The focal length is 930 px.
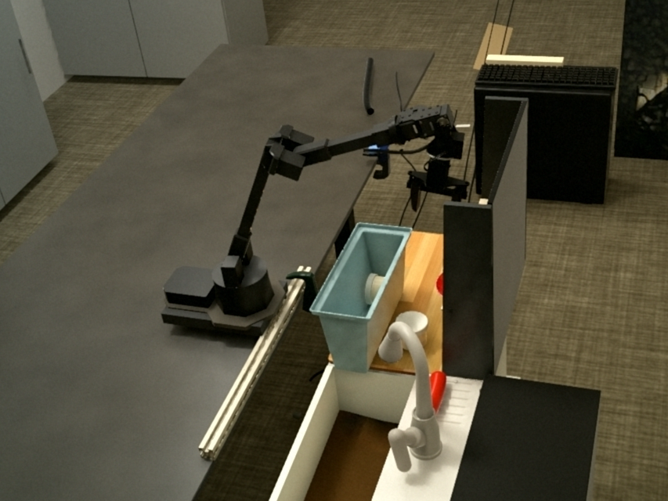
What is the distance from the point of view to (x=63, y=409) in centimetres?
163.2

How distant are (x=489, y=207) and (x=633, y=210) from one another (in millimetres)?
1985

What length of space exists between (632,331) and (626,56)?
1066 mm

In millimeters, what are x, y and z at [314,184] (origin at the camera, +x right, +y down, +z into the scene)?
(-46, -154, 2164)

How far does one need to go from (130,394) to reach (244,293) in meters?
0.268

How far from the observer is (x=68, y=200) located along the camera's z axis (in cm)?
222.2

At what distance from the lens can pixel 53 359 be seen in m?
1.746

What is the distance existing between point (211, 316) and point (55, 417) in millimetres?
325

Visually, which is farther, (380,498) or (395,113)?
(395,113)

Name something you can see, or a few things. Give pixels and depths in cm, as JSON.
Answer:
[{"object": "black ridged slab", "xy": [500, 74], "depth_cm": 307.1}, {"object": "light blue bin", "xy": [363, 254], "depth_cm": 169.2}]

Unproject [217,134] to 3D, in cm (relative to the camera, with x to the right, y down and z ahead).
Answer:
(-30.4, -30.3, 242.1)

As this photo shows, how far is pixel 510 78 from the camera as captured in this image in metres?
3.039

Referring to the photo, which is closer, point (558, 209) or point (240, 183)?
point (240, 183)

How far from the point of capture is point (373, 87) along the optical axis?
8.367ft

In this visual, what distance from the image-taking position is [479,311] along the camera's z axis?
1.440 m

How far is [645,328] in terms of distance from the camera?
2659mm

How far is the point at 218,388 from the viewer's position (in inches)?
64.31

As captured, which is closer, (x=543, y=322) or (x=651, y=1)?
(x=543, y=322)
